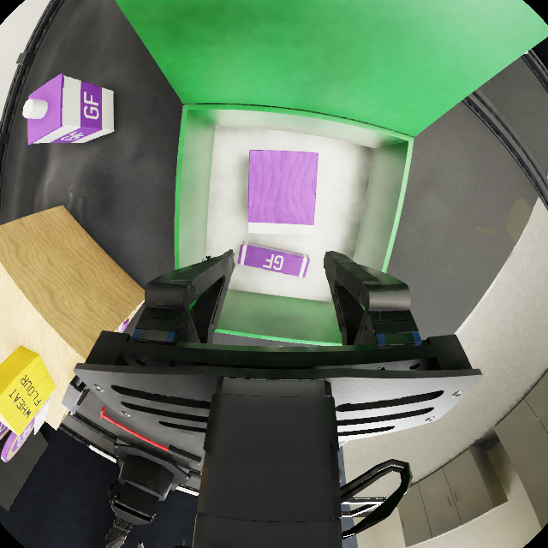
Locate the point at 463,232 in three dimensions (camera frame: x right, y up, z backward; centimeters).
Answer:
(21.7, 4.8, -23.4)

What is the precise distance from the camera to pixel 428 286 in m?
0.262

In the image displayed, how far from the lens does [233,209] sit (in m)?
0.225

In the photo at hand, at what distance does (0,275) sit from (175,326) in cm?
22.1

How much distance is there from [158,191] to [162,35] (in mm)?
183

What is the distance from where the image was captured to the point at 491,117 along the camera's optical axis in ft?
0.539

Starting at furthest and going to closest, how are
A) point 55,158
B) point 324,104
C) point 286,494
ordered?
point 55,158
point 324,104
point 286,494

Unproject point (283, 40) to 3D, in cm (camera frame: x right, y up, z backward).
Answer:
(0.4, 9.4, -7.3)

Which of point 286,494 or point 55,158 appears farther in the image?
point 55,158

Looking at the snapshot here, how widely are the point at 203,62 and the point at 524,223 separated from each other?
1.288ft

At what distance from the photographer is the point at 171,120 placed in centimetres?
20.5

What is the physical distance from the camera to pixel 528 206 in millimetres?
210

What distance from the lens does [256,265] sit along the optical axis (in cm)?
23.2

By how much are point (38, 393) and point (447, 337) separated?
334mm

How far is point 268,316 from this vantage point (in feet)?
0.718

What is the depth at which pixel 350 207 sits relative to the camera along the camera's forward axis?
22.0 cm

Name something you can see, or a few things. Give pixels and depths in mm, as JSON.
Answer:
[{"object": "red stick", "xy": [172, 449], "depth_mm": 417}, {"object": "purple box", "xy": [269, 211], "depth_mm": 193}, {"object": "purple white carton", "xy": [42, 114], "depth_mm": 121}, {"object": "bar", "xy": [281, 261], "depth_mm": 229}, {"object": "flour", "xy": [32, 375], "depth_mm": 156}]
